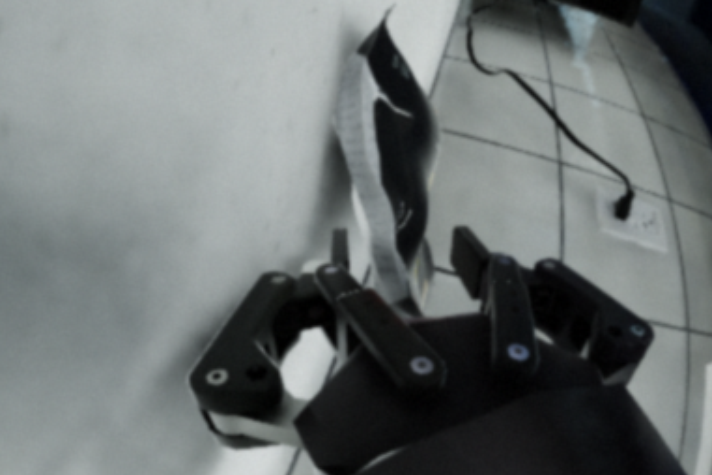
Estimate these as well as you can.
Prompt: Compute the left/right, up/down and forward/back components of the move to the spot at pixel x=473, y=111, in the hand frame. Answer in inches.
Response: 6.6 right, 1.9 up and 12.6 forward

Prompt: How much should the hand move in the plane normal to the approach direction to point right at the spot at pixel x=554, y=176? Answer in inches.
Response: 9.7 right and 0.8 down

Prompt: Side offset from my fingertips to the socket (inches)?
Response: 13.1 right

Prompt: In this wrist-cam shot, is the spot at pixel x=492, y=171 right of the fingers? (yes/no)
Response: yes

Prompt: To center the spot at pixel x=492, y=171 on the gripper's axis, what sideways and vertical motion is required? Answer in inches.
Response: 6.3 right and 0.7 down

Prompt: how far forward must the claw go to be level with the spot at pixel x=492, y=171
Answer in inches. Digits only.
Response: 8.9

